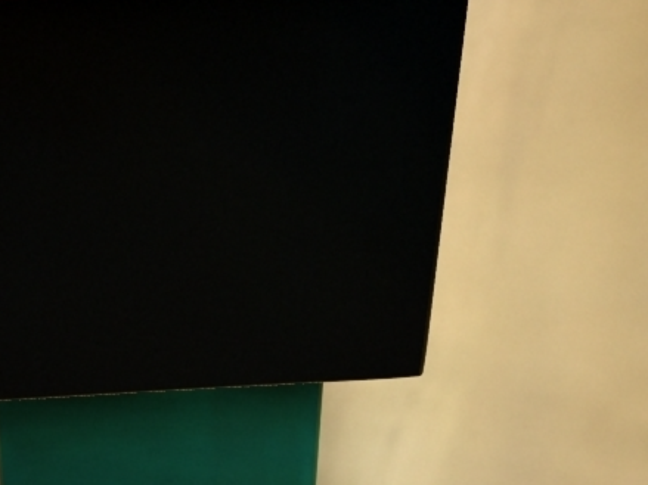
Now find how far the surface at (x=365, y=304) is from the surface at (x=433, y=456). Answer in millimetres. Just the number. 69
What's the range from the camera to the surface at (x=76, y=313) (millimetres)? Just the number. 227
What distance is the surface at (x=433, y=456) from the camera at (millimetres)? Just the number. 296
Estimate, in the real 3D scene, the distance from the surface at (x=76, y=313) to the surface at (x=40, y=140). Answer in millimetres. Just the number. 26
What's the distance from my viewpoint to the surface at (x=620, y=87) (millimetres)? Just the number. 378
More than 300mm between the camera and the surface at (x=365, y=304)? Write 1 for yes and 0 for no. 0
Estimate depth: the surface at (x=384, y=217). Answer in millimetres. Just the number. 225
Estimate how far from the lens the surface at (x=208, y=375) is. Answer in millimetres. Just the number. 237
